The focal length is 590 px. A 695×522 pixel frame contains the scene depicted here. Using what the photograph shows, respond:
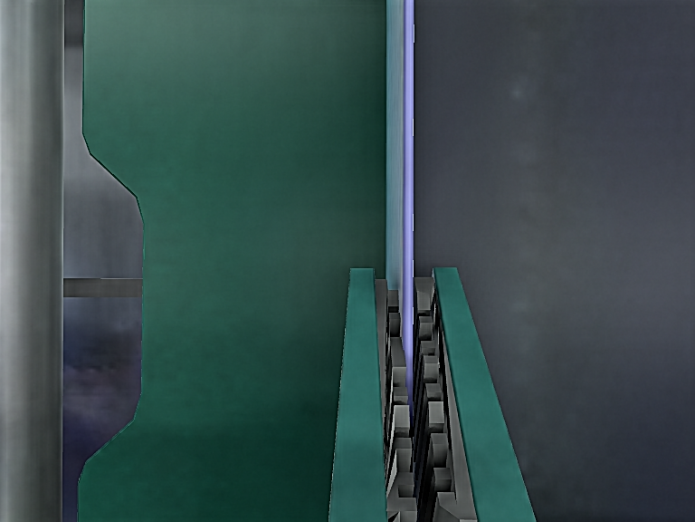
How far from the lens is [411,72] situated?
0.286 ft

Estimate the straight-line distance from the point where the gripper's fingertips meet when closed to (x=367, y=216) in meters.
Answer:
0.12

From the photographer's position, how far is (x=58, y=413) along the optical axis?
0.26 metres

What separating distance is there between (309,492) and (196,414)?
5.1 centimetres

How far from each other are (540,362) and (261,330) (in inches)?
4.61

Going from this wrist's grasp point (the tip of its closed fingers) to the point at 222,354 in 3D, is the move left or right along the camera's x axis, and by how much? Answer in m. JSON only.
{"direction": "left", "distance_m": 0.057}

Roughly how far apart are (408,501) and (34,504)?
0.24m

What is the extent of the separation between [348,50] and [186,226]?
0.09m

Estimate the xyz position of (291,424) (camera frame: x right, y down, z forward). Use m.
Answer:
(-0.021, 0.061, 0.220)

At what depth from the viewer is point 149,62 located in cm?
22.0

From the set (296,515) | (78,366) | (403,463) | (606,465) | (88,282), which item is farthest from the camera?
(78,366)

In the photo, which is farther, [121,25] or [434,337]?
[121,25]

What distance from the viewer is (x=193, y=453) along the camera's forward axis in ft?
0.72

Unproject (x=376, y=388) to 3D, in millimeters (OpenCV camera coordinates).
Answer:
(4, 17, 81)

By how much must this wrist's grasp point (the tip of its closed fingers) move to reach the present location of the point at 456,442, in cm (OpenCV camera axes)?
(0.4, 1.2, -3.3)

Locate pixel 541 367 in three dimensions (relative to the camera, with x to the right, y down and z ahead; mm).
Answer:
(43, 24, 130)

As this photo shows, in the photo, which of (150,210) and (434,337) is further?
(150,210)

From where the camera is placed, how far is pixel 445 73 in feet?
0.43

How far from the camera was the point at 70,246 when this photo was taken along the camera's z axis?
3.241 feet

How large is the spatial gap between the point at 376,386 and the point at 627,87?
0.310 ft

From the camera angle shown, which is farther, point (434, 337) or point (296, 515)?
point (296, 515)

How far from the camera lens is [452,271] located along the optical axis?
3.93 inches

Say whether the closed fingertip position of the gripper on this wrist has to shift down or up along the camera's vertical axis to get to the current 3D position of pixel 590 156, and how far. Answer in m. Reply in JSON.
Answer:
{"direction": "up", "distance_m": 0.034}

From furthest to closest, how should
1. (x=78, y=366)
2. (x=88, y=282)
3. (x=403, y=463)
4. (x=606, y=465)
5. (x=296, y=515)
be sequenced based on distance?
(x=78, y=366) > (x=88, y=282) > (x=296, y=515) > (x=606, y=465) > (x=403, y=463)

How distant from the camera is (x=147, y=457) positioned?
220mm

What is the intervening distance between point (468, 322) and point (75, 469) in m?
1.07

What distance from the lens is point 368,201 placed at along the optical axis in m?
0.22
